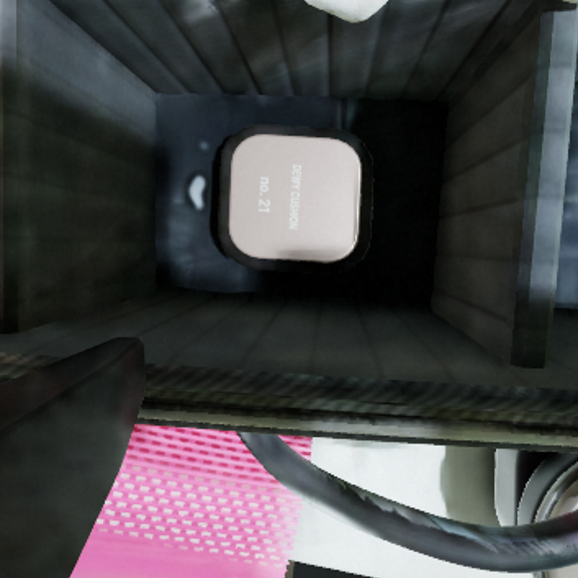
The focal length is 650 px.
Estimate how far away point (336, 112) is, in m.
0.28
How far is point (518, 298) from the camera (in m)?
0.16
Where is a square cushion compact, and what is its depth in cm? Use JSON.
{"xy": [323, 205], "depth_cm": 26.2}
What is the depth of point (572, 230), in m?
0.28
